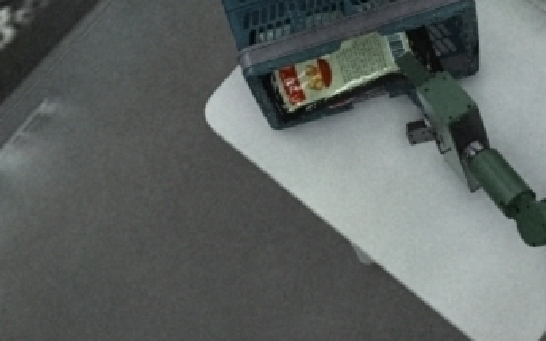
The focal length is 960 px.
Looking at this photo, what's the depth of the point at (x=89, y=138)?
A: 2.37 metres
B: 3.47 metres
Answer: A
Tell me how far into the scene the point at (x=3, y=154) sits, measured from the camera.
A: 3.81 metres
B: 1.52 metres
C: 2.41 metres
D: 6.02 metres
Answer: C
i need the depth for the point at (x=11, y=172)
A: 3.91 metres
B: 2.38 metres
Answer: B
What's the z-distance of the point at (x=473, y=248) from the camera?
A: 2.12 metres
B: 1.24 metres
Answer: B
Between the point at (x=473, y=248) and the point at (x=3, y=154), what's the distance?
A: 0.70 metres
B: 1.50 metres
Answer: B
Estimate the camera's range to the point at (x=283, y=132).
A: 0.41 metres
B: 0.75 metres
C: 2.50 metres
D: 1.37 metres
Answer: D
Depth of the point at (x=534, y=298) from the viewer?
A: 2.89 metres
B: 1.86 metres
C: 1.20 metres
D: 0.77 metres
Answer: C
